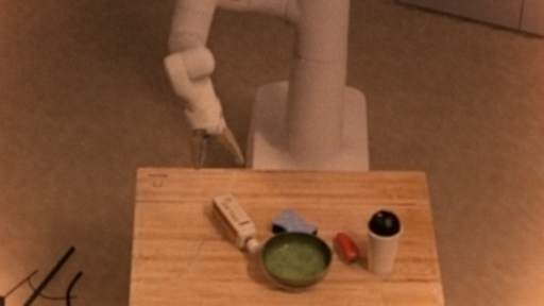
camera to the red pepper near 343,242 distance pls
about 15.3 feet

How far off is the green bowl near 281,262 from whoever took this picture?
about 15.1 feet

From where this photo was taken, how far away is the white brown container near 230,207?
about 15.5 feet

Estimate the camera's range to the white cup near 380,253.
about 15.0 feet

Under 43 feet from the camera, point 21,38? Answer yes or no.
yes

